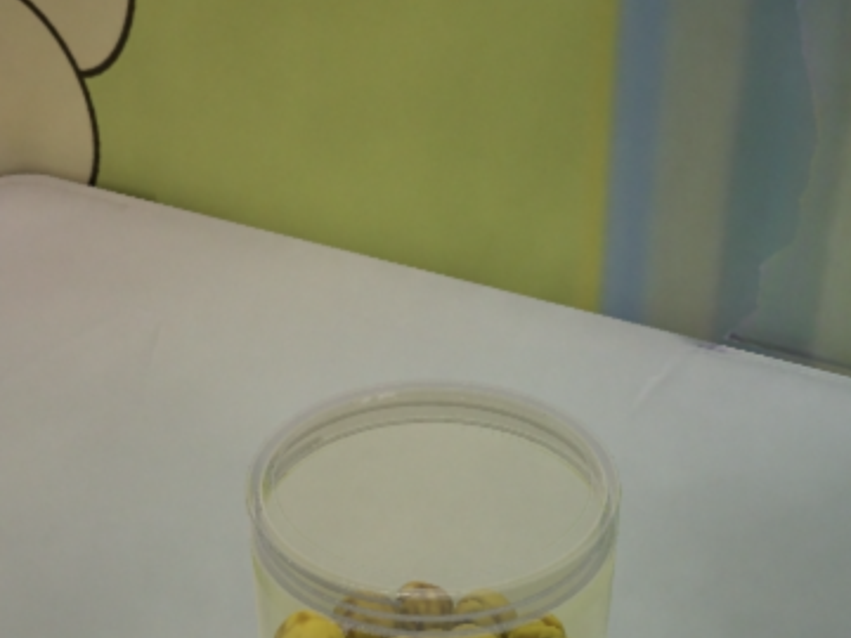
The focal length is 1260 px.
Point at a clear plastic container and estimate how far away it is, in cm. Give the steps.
Position in the image: (462, 502)
Edges: (245, 509), (618, 509)
Size in the image = 618 − 245 = 373 px
True size ≈ 9.4 cm
Distance = focal length × true size ÷ size in the image = 1260 × 9.4 ÷ 373 = 31.8 cm
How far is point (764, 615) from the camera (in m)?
0.464
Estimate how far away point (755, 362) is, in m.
0.623
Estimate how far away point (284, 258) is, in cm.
72.3
